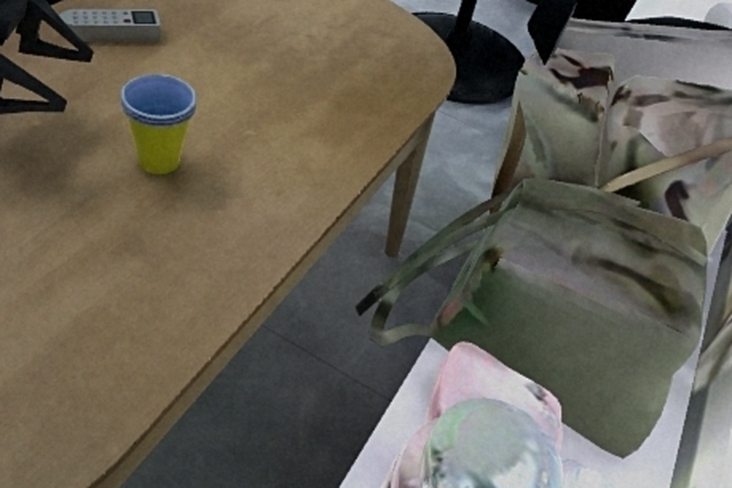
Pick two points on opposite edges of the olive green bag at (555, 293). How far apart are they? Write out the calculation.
Actual span ≈ 26.1 cm
Opposite edges: (432, 236), (690, 356)
Span in the image = sqrt((690 - 432)^2 + (356 - 236)^2) = 285 px
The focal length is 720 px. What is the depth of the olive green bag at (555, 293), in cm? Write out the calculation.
Distance = focal length * actual span / span in the image = 720 * 26.1 / 285 = 65.9 cm
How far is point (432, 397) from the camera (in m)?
0.693
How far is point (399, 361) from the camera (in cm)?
122.7
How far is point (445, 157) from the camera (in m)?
1.648
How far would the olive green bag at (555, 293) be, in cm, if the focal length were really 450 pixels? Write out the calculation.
Distance = focal length * actual span / span in the image = 450 * 26.1 / 285 = 41.2 cm
